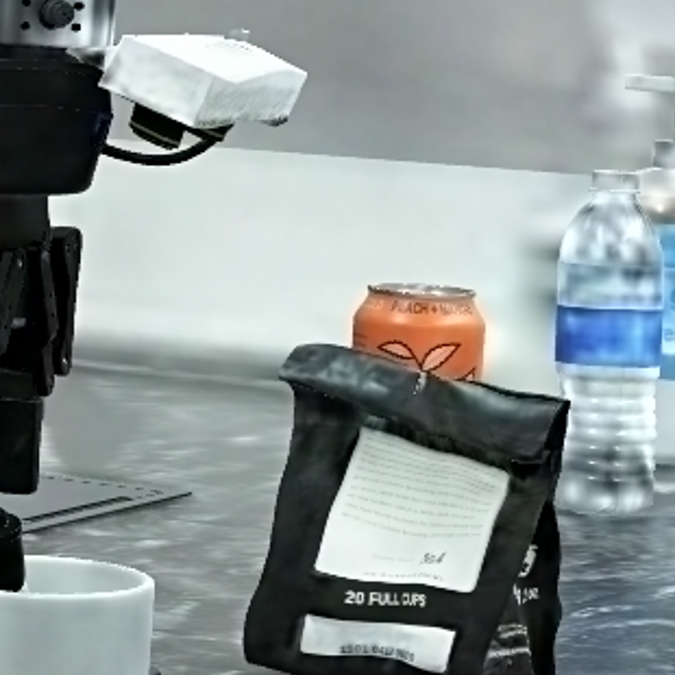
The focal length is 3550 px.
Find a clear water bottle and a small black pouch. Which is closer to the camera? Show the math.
Clear water bottle: at (597, 384), depth ≈ 210.2 cm
Small black pouch: at (403, 497), depth ≈ 155.6 cm
Compare the depths: 155.6 < 210.2
Closer to the camera: small black pouch
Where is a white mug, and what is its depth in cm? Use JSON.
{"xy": [55, 654], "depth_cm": 119.2}
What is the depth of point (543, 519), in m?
1.546
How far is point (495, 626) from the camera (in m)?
1.501
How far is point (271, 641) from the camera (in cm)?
155.0
